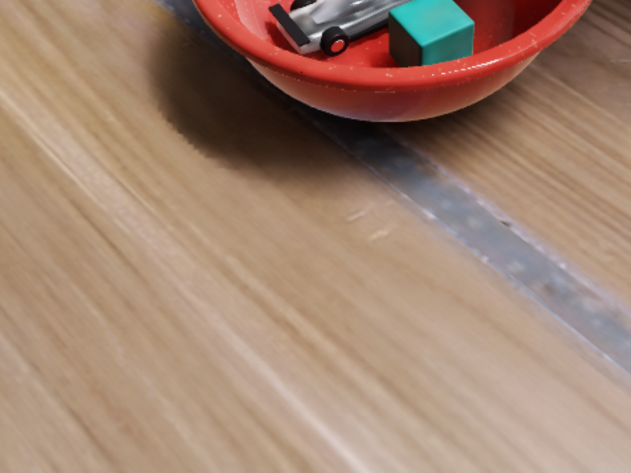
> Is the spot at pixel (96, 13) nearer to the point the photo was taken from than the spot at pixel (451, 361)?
no
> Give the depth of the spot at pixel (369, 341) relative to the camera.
43.1 centimetres
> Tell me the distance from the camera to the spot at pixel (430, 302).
43.9 centimetres
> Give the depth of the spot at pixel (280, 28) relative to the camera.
51.4 centimetres
